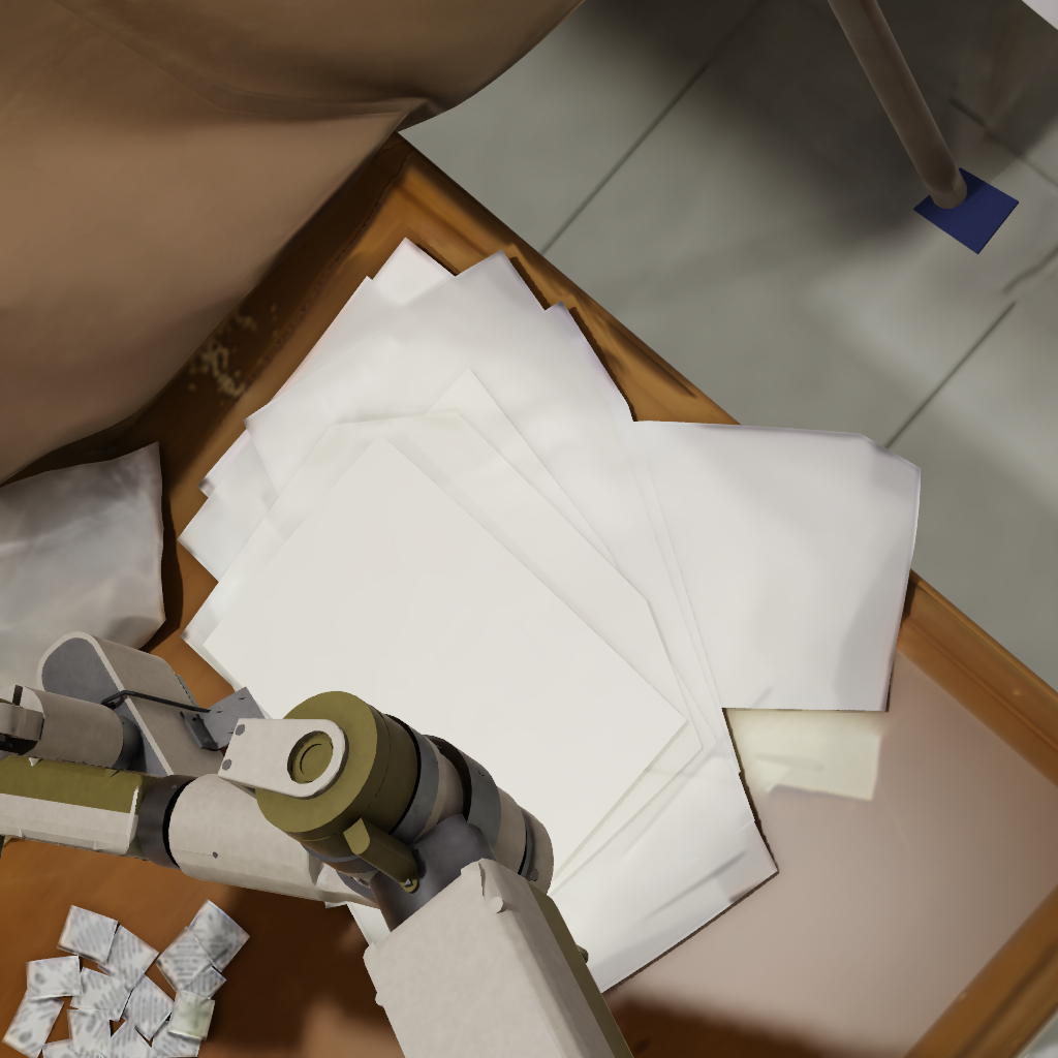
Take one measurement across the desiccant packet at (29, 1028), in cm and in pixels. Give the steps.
Real span ≈ 3.9 cm
Edge pixels: (18, 1051), (45, 997)
Apparent span = √((45 − 18)² + (1051 − 997)²) = 60 px
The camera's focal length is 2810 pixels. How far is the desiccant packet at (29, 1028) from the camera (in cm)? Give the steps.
Distance from the camera = focal length × real span / apparent span = 2810 × 3.9 / 60 = 182.7 cm
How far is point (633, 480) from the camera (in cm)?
176.5
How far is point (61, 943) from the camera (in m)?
1.823
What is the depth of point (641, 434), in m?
1.774
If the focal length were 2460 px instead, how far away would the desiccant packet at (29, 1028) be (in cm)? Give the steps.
Distance from the camera = focal length × real span / apparent span = 2460 × 3.9 / 60 = 159.9 cm
